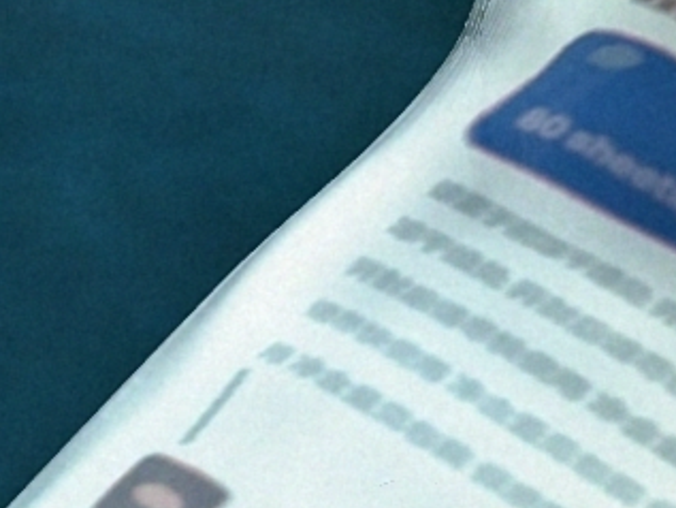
How far does the surface at [600, 323] lie from the point of view of this shot? Answer in centimeters.
about 49.7 cm
If I drew a straight line from the surface at [600, 323] to the surface at [156, 218], how long would it be? Answer in centimeters.
about 7.3 cm
How far into the scene is the surface at [506, 455], counting from the camera? Answer in centimeters.
about 48.5 cm
What's the range from the camera to the surface at [26, 50]? Answer in centimeters.
about 56.6 cm
please estimate depth for the surface at [534, 97]
Answer in centimeters.
about 52.3 cm
